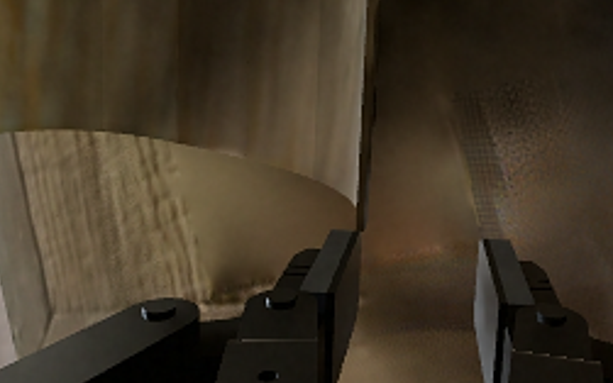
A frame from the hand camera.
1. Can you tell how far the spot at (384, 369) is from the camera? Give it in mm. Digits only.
271
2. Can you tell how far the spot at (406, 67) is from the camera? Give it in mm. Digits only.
236
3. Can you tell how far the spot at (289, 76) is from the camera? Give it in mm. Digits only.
253
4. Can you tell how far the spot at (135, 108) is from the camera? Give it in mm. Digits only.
309
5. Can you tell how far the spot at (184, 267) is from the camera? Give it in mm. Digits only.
346
